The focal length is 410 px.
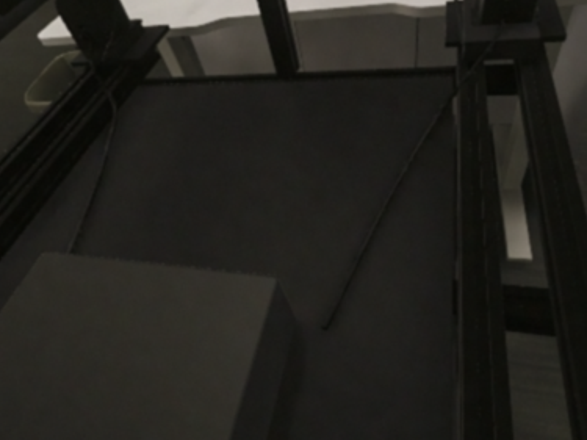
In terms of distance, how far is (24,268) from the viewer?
1.563ft

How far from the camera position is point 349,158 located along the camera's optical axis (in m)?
0.477

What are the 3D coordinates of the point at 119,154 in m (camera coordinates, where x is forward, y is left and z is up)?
(0.577, 0.240, 0.092)

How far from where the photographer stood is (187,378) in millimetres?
280

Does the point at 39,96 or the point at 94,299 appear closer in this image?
the point at 94,299

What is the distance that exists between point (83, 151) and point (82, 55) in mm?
226

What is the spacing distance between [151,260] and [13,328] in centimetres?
13.5

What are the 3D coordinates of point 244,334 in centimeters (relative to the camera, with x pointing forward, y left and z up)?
(29.1, 3.4, -8.0)

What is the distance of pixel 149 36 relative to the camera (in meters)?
0.709

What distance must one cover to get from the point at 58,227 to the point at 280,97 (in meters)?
0.331

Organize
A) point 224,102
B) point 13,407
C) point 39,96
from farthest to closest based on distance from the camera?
point 39,96 > point 224,102 > point 13,407

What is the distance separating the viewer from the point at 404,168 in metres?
0.440

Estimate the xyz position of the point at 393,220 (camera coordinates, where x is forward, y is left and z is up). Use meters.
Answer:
(0.409, -0.101, 0.000)

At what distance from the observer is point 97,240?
480 mm

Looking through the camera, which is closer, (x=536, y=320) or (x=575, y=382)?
(x=575, y=382)

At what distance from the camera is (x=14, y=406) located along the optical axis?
0.295 metres

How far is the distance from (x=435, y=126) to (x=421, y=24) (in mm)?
947

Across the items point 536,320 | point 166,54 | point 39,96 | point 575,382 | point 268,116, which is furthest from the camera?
point 39,96

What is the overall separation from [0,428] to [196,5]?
2.612 feet

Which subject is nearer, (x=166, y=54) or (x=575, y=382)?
(x=575, y=382)

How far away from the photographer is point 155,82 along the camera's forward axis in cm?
70.1

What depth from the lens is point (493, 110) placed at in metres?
1.428
